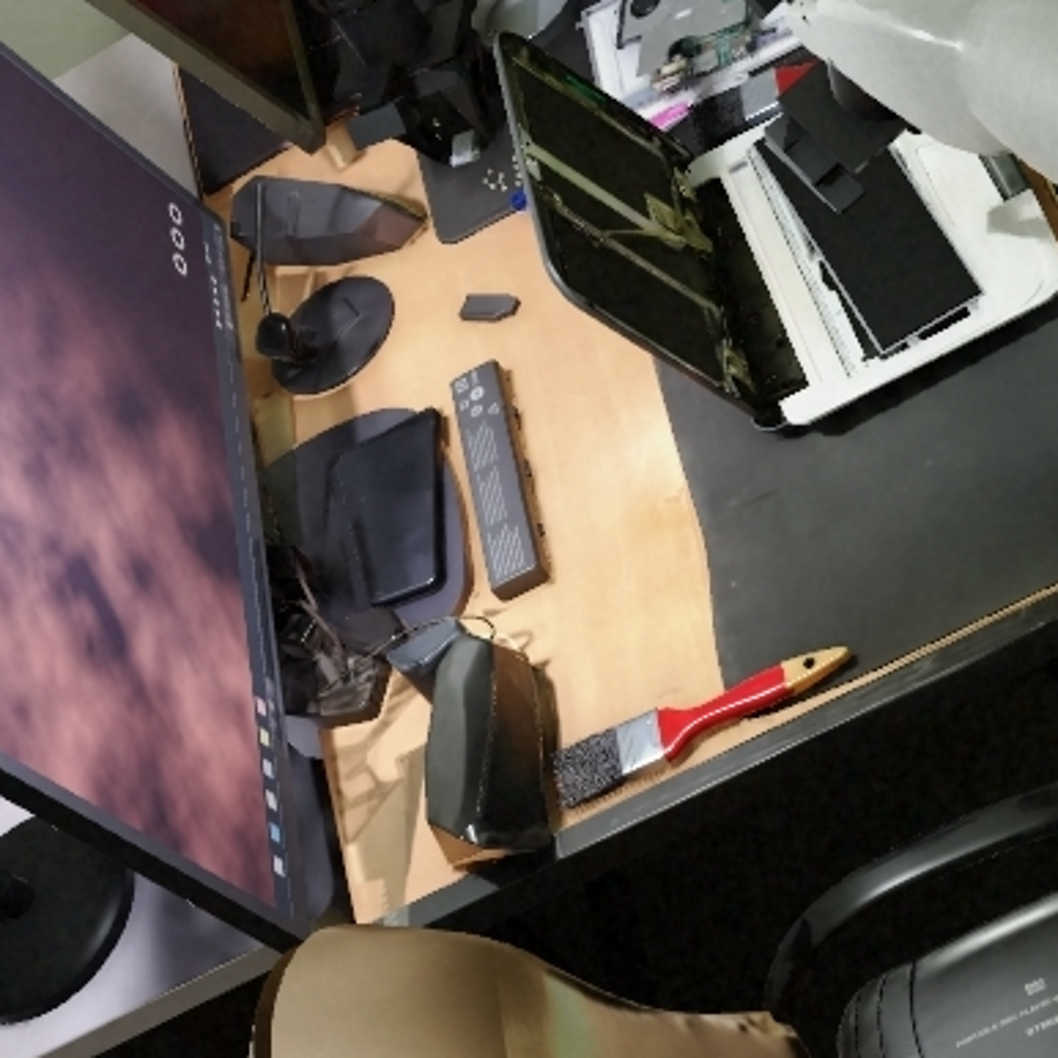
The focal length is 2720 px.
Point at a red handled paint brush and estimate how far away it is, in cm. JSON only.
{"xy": [598, 763], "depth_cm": 163.0}
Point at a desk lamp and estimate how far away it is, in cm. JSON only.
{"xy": [80, 903], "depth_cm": 185.3}
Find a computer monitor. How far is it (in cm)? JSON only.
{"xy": [138, 428], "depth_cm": 173.7}
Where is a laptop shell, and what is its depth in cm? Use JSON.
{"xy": [629, 217], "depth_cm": 175.0}
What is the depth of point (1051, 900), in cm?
156.5
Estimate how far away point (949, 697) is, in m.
1.549
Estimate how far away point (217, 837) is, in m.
1.558
